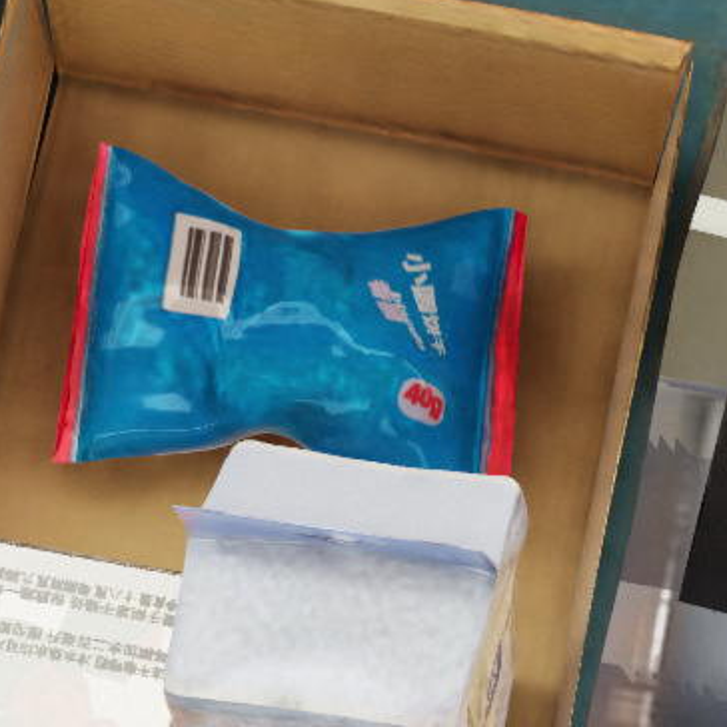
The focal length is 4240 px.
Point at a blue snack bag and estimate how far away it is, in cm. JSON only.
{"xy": [354, 382], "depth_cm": 159.9}
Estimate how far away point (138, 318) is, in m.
1.61
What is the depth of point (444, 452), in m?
1.61
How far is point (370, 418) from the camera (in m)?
1.60
